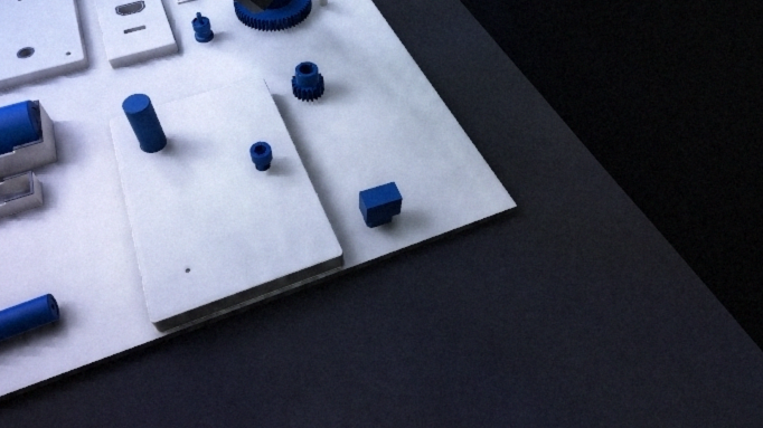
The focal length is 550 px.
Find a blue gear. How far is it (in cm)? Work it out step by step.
Location: (311, 78)
Edges: (307, 61), (307, 101)
Span in the image = 101 - 61 = 40 px
True span ~ 2.7 cm
Depth = focal length * true span / span in the image = 550 * 2.7 / 40 = 37.1 cm
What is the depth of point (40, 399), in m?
0.274
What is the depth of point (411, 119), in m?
0.372
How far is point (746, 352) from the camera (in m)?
0.284
